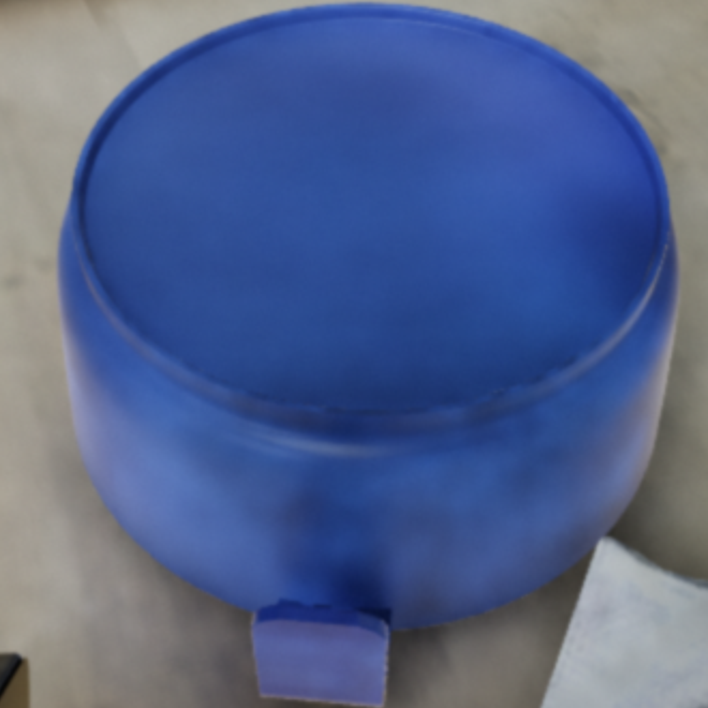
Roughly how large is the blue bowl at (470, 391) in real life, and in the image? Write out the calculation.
Actual span ≈ 10.9 cm
Opposite edges: (105, 505), (632, 115)
Apparent span = √((632 − 105)² + (505 − 115)²) = 656 px
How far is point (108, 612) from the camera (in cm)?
21.2
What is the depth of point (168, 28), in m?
0.317
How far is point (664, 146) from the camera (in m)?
0.290
